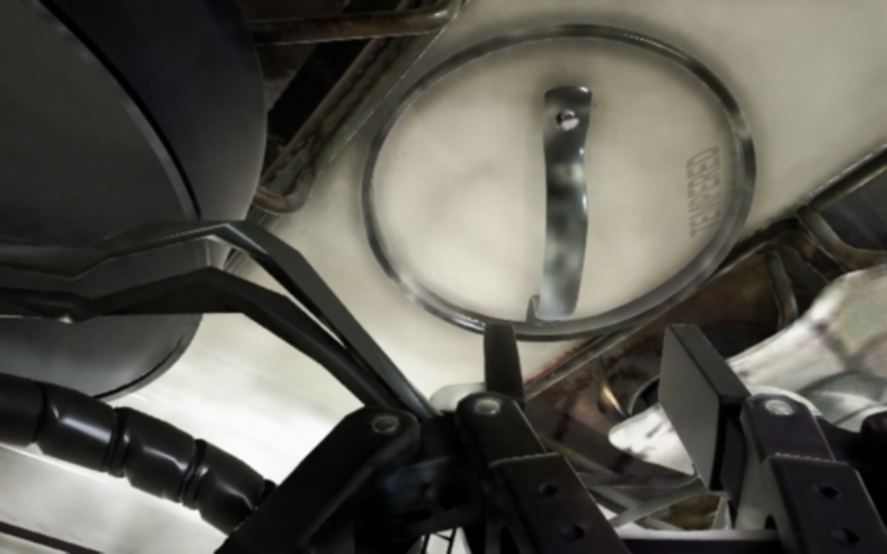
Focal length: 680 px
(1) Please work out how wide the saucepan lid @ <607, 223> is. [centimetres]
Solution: 16.2
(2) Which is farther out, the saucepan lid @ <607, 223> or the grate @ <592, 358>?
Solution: grate
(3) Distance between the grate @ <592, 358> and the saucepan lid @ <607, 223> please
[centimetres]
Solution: 10.2
